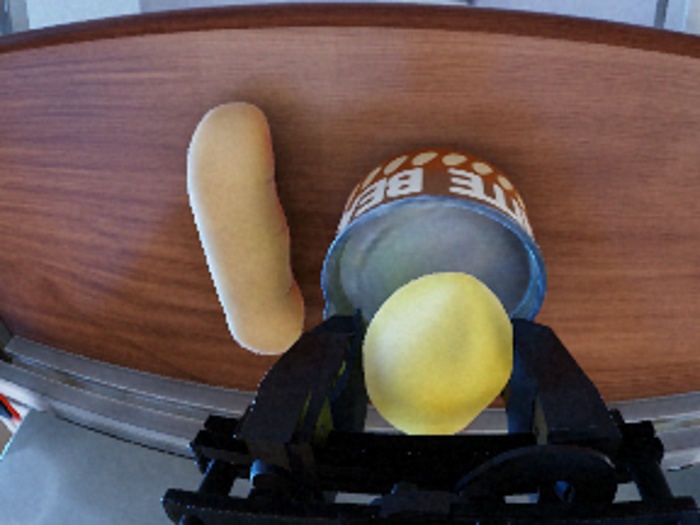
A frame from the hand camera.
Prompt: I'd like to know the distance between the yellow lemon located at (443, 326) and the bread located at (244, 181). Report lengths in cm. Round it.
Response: I get 7 cm.

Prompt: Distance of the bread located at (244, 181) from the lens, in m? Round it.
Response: The bread located at (244, 181) sits about 0.13 m away.

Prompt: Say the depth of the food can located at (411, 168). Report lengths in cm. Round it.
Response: It's roughly 13 cm from the lens.

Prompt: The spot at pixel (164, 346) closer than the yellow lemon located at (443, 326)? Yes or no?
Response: no

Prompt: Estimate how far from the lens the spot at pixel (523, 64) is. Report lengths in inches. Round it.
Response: Somewhere near 5 in.

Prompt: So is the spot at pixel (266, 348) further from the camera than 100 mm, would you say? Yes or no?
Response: yes

